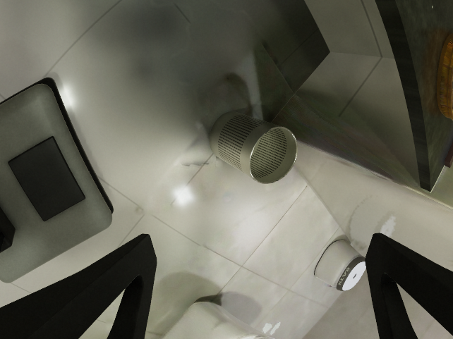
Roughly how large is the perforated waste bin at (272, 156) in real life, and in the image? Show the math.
True size: about 34.0 cm
Edges: (209, 135), (294, 162)
Apparent size = sqrt((294 - 209)^2 + (162 - 135)^2) = 89 px
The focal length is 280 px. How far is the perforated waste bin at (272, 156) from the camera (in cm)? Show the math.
Distance from the camera = focal length * true size / apparent size = 280 * 34.0 / 89 = 107.0 cm
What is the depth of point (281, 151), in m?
1.013
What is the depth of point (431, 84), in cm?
44.6
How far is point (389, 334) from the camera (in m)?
0.070
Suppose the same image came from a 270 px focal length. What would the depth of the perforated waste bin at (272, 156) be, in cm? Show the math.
Distance from the camera = focal length * true size / apparent size = 270 * 34.0 / 89 = 103.1 cm
